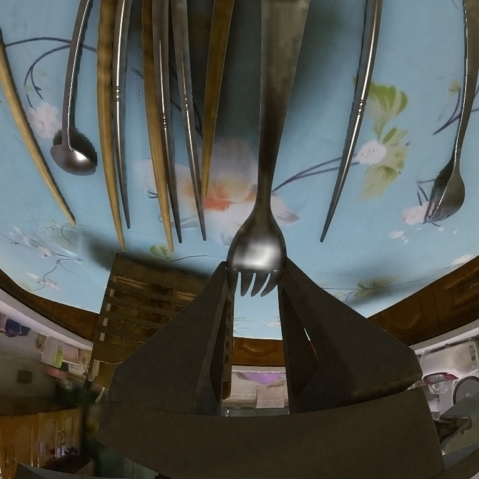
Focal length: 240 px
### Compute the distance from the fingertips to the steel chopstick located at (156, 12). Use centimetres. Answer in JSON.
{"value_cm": 12.2}

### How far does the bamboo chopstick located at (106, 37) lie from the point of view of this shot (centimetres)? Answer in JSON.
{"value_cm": 7.0}

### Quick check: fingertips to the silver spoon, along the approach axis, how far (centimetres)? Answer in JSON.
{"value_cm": 4.1}

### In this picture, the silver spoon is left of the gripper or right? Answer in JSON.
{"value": "left"}

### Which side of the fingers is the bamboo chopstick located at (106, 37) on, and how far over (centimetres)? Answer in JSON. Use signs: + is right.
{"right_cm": -6.6}

